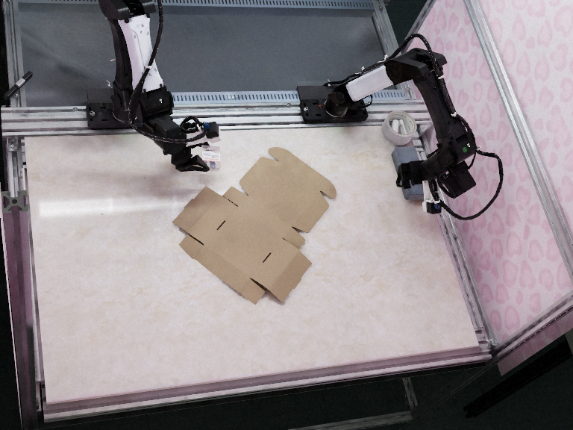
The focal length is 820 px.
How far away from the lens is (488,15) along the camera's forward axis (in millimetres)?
2212

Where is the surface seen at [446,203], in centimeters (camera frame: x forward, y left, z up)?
(242.8, -47.2, 3.4)

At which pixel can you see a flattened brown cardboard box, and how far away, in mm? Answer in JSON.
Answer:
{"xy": [288, 195], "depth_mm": 2242}

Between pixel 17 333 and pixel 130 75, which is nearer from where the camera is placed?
pixel 17 333

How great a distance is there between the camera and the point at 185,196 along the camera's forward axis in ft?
7.11

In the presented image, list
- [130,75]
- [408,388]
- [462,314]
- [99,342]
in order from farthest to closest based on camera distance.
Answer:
[408,388]
[462,314]
[130,75]
[99,342]

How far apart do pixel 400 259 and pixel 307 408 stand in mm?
787

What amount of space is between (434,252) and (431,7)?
0.76 metres

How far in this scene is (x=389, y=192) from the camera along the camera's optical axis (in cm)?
234.5

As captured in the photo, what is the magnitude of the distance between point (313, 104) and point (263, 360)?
0.80m

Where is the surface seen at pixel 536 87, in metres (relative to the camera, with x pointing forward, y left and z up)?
(2.033, -0.618, 0.314)

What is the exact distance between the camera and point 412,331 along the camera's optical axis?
2143 millimetres

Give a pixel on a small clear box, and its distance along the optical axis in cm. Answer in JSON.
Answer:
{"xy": [210, 153], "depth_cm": 217.5}

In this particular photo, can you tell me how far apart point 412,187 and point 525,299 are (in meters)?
0.45

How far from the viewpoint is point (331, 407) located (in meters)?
2.80

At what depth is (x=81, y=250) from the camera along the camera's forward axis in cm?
201.6

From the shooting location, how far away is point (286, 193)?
7.363 ft

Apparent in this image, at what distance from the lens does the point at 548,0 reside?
1975mm

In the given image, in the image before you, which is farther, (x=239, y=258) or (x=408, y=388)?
(x=408, y=388)
